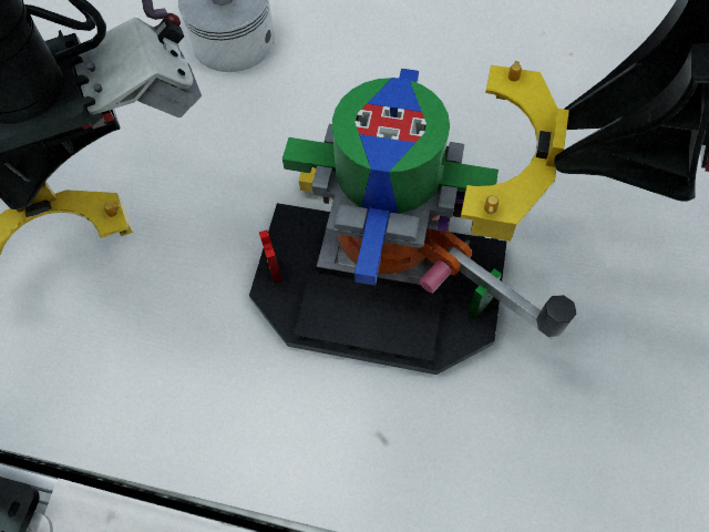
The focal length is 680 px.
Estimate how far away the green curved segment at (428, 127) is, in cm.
46.6
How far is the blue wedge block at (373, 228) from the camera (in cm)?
43.5
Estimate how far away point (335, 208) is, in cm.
47.4
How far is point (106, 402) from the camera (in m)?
0.531
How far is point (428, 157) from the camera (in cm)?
42.8
